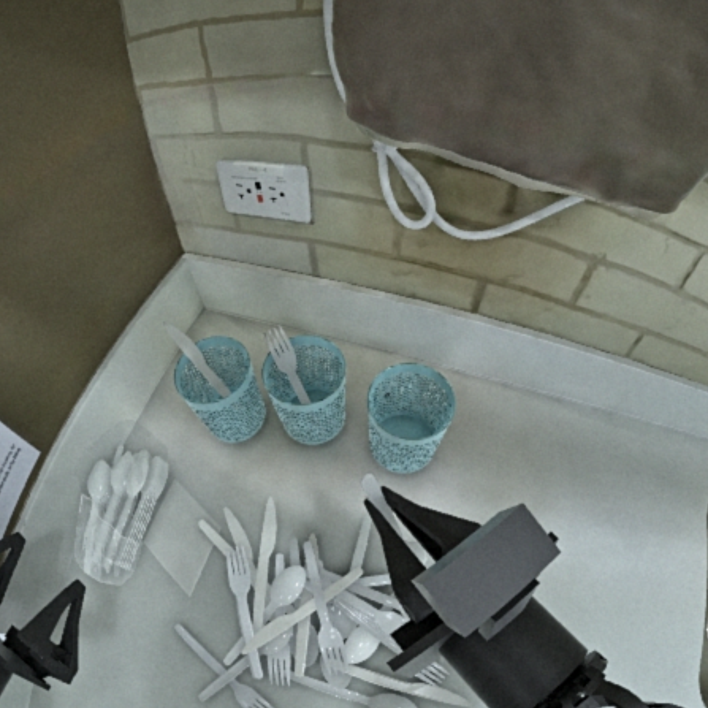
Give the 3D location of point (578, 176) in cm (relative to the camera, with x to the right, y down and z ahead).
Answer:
(11.6, -9.7, 17.5)

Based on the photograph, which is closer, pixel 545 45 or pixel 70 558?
pixel 545 45

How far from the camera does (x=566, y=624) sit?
1.118ft

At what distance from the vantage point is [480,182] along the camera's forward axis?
1.129 feet

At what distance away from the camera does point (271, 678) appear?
320 millimetres

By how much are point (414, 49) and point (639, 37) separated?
0.110 metres

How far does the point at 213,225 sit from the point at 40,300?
24.7 cm

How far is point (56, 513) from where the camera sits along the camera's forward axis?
1.217ft

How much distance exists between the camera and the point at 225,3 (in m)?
0.261

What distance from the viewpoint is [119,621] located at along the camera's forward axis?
0.351 meters

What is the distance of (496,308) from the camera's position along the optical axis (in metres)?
0.461

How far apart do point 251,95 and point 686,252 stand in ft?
1.531

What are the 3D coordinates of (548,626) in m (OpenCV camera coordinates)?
(0.088, 0.127, 0.140)

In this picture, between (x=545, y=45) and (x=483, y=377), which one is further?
(x=483, y=377)

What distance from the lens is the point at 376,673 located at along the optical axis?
322mm

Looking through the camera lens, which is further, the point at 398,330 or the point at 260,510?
the point at 398,330

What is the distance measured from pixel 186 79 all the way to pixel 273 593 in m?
0.555
